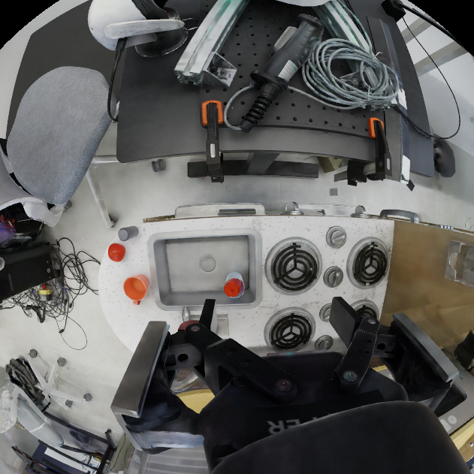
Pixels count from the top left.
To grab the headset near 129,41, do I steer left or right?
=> left
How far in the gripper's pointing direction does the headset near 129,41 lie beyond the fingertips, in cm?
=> 8.2
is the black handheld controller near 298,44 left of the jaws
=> No.
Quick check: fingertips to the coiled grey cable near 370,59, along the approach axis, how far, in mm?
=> 123
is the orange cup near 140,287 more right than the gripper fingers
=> No.
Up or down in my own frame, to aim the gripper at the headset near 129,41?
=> up
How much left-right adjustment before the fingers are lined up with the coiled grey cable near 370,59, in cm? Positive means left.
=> -17.7
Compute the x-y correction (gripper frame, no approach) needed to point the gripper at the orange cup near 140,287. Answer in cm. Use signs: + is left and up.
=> [25.3, -12.1]
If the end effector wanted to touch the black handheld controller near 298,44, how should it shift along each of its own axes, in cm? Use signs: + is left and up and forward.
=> [-6.2, 32.4, 13.7]
